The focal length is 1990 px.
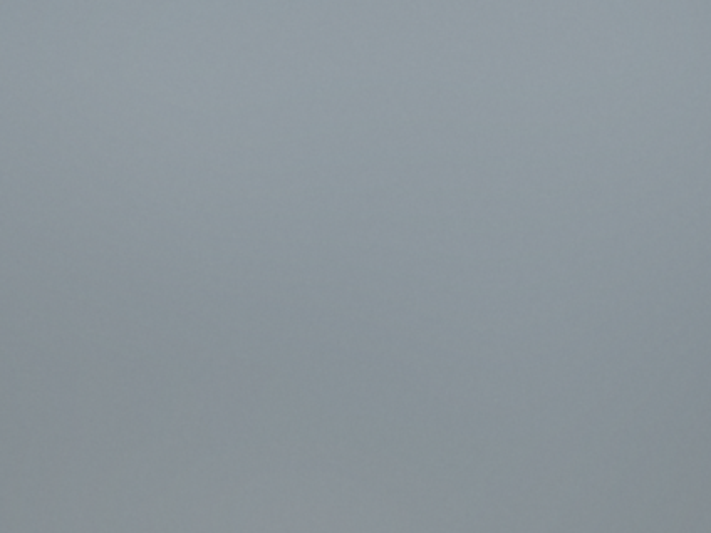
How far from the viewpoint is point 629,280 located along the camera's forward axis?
1.981 feet

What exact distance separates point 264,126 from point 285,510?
0.124 metres

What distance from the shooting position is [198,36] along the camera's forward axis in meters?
0.614

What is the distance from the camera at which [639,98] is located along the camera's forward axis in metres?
0.593

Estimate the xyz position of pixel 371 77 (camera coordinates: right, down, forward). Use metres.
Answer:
(0.005, -0.057, 0.607)

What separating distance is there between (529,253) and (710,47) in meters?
0.083

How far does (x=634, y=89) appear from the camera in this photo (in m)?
0.592

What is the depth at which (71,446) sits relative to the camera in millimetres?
648

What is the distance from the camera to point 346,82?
0.608m

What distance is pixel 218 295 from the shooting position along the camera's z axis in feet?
2.064

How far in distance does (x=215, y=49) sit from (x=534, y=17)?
99 mm

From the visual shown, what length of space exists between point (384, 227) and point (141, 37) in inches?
3.76

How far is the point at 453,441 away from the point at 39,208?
0.151 metres

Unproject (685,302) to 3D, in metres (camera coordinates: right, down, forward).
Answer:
(0.100, 0.011, 0.602)

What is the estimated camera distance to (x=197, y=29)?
24.17 inches

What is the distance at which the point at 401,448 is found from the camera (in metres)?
0.628

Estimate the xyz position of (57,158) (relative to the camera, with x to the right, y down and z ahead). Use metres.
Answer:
(-0.094, -0.034, 0.630)

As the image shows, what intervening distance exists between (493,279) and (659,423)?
0.222ft
